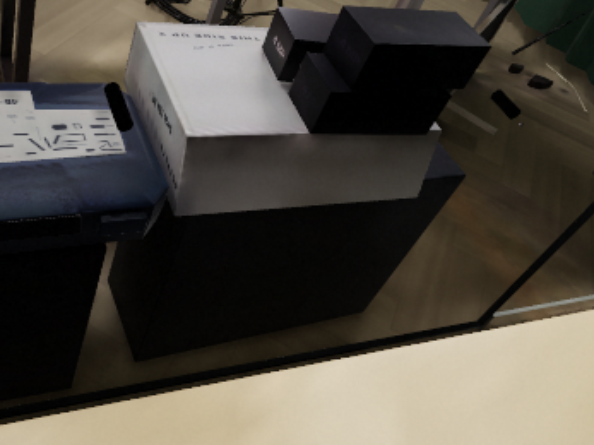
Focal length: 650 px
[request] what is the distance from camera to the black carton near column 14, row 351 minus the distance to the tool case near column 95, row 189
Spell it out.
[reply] fifteen centimetres
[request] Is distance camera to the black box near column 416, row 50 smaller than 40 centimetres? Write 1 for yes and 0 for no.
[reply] 0
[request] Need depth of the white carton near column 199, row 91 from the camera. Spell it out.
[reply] eighty-nine centimetres
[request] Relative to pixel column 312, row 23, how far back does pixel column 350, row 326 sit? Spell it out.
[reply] forty-seven centimetres
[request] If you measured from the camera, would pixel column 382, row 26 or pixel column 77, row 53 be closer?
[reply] pixel column 382, row 26
